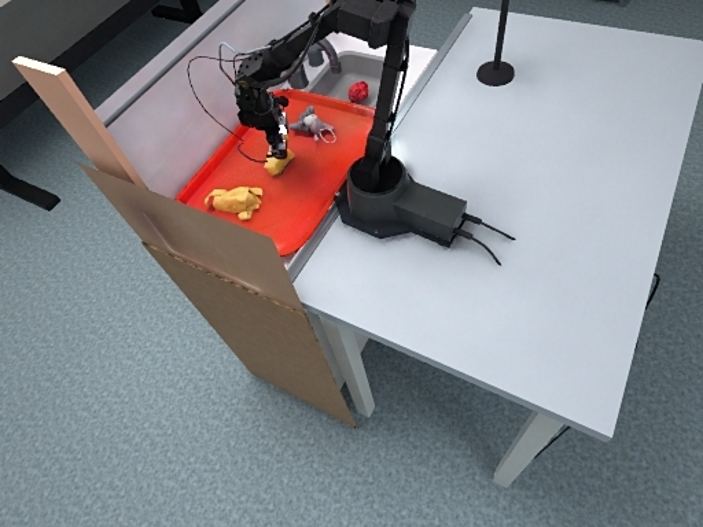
viewer distance to the grey plush toy at (313, 126): 97.4 centimetres
the brown cardboard panel at (273, 350) depth (from camera): 110.7 centimetres
the yellow cloth at (238, 202)/the surface at (665, 468) closer to camera: the yellow cloth at (238, 202)
measured depth of the surface at (326, 174): 93.3 centimetres
the surface at (595, 192) or the surface at (415, 520) farther away: the surface at (415, 520)
the surface at (383, 443) depth from viewpoint: 135.6 centimetres
deeper of the surface at (578, 432) and the surface at (18, 362): the surface at (18, 362)
